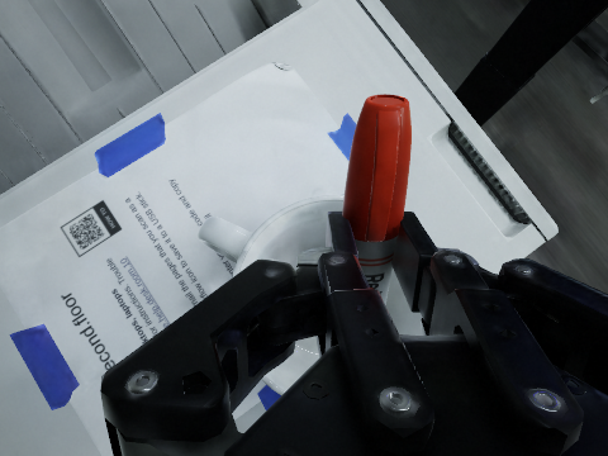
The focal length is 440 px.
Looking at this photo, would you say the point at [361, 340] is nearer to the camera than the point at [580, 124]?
Yes.
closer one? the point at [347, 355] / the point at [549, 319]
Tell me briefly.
The nearer one is the point at [347, 355].
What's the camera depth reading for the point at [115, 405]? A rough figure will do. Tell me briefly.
The point at [115, 405] sits about 8 centimeters away.
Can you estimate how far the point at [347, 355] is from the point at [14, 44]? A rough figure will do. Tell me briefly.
approx 46 centimeters
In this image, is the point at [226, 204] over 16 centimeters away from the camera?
Yes.
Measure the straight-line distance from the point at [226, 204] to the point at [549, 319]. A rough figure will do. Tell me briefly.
I get 26 centimeters.
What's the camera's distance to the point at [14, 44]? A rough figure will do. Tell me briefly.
Roughly 40 centimeters from the viewpoint.
